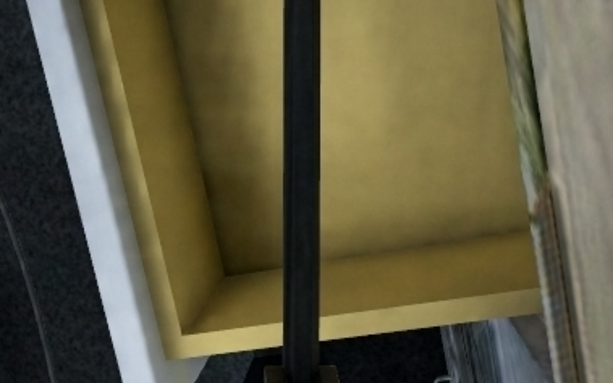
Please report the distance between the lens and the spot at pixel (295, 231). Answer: Depth: 17.5cm.
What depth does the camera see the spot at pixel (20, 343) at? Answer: About 123.4cm from the camera.
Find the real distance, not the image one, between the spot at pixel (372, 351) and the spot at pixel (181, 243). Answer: Roughly 89.1cm in a straight line.
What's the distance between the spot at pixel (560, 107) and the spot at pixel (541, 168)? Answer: I'd say 2.5cm.
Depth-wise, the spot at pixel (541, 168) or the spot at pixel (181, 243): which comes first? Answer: the spot at pixel (541, 168)
